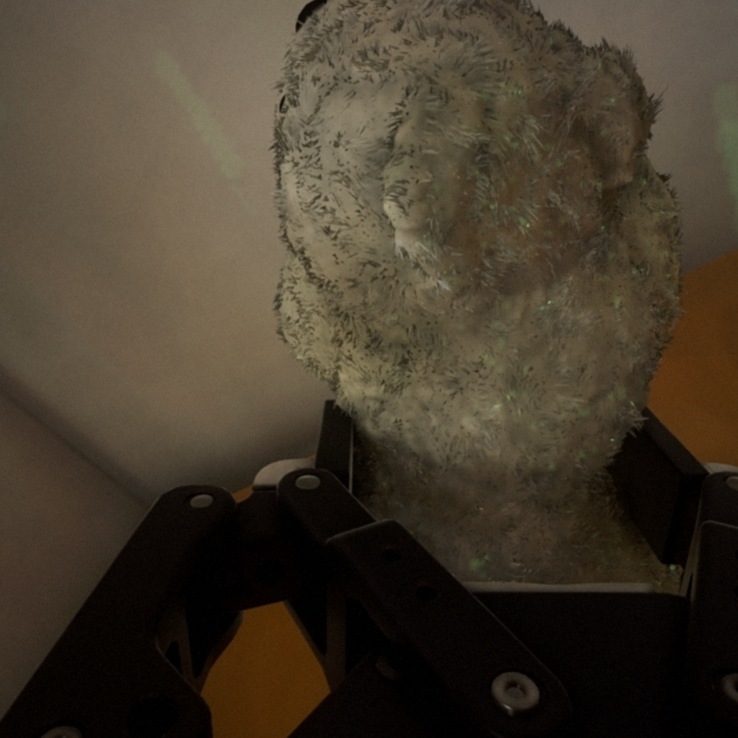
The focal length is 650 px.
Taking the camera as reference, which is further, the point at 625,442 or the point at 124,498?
the point at 124,498

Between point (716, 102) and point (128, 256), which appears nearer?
point (716, 102)

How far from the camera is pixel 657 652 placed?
8.5 cm

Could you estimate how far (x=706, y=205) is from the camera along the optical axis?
39.3cm

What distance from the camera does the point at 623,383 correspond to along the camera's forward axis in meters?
0.136

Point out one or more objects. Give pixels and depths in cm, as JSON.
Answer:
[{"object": "white teddy bear", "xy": [402, 113], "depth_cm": 9.7}]

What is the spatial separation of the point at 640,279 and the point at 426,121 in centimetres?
7.4

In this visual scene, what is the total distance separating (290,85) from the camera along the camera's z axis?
125mm

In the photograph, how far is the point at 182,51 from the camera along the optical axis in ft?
1.233

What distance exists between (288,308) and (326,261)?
0.054 metres

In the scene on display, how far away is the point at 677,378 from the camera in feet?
1.011

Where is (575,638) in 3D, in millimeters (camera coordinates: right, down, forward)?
(28, 36, 88)

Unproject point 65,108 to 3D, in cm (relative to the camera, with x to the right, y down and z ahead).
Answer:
(-18.7, -16.0, 40.4)

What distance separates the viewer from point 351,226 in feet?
0.364

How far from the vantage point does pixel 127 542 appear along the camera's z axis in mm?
102

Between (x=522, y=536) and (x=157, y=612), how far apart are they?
0.237 feet

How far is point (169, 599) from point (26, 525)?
19.71 inches

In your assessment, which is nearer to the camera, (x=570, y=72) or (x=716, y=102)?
(x=570, y=72)
